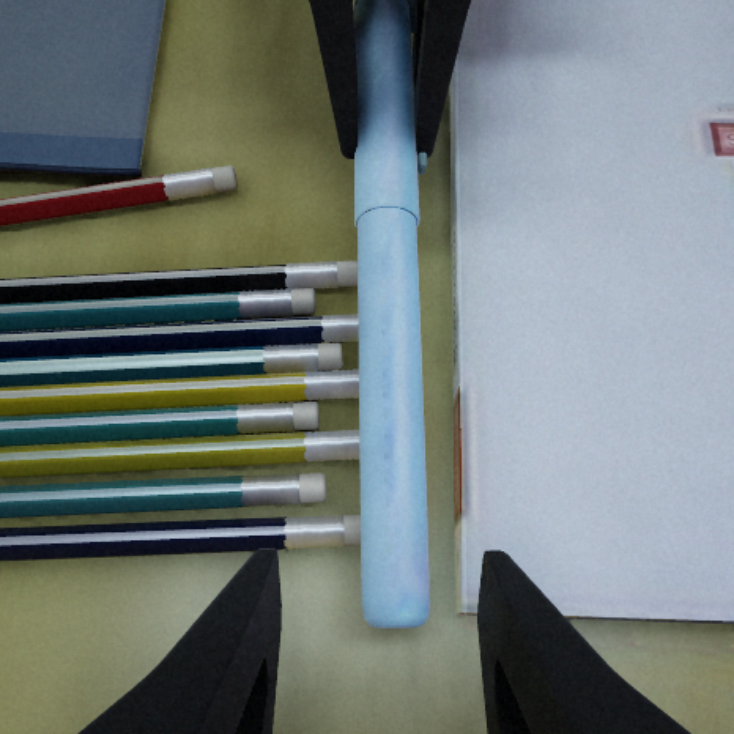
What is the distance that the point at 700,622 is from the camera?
0.526 ft

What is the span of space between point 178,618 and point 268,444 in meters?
0.043

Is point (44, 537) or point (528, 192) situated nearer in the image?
point (44, 537)

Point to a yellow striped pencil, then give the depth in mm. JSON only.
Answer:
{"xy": [276, 454], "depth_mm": 168}

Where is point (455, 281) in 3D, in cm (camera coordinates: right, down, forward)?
(2.2, -2.1, 18.0)

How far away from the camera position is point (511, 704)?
0.094 m

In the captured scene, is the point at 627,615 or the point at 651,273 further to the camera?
the point at 651,273

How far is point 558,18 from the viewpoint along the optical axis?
0.685ft

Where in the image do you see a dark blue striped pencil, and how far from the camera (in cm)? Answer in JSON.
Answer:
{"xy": [22, 537], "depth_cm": 16.0}

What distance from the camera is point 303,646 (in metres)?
0.159

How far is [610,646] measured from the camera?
0.159m

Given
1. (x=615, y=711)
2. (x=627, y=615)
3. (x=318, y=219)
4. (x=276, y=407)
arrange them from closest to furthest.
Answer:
(x=615, y=711) → (x=627, y=615) → (x=276, y=407) → (x=318, y=219)

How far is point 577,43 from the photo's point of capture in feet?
0.673

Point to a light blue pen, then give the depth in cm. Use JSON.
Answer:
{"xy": [394, 369], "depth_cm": 13.4}

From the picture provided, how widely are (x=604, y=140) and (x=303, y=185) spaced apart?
8.2cm

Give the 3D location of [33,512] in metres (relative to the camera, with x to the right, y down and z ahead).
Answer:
(-0.076, 0.033, 0.165)

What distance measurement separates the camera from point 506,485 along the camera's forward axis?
0.519ft

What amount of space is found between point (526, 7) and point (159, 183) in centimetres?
11.8

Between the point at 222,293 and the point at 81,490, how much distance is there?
5.7 cm

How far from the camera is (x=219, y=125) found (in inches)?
8.26
